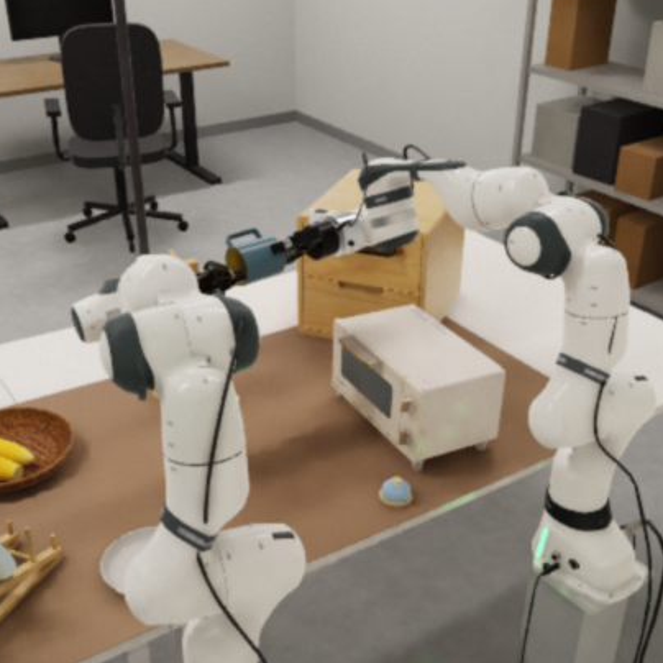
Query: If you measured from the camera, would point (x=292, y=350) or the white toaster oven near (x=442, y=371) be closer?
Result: The white toaster oven near (x=442, y=371).
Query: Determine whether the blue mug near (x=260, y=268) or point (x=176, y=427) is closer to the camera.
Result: Point (x=176, y=427).
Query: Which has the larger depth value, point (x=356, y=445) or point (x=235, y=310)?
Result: Point (x=356, y=445).
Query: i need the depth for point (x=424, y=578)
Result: 8.9 ft.
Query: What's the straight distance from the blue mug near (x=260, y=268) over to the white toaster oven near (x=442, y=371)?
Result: 1.4 ft.
